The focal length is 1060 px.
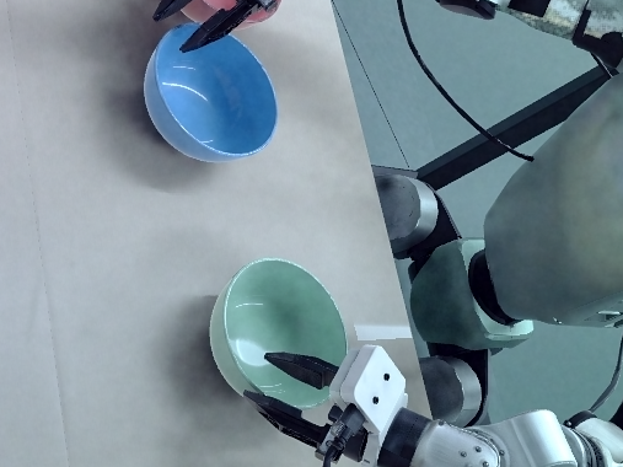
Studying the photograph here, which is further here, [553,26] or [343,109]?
[343,109]

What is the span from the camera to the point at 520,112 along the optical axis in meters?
2.03

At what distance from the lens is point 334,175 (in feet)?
3.57

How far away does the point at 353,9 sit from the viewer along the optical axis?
251.0 centimetres

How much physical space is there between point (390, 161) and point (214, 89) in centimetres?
141.0

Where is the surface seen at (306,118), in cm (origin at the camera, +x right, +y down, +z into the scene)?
(-0.5, -11.8, 109.3)

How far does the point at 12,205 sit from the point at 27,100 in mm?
100

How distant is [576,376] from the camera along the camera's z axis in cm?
254.3

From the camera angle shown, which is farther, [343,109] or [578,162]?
[343,109]

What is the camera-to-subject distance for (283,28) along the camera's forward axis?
1121 mm

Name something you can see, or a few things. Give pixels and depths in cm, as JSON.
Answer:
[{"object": "blue bowl", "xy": [239, 112], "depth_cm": 100.6}]

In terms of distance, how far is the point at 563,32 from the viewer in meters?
1.04

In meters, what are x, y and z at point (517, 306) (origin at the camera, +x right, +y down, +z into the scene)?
(0.223, 0.079, 1.152)

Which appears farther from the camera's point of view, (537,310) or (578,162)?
(537,310)

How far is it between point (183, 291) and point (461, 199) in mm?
1667

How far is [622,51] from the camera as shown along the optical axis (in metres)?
1.02

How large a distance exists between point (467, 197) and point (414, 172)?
0.36 metres

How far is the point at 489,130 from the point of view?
207.8 cm
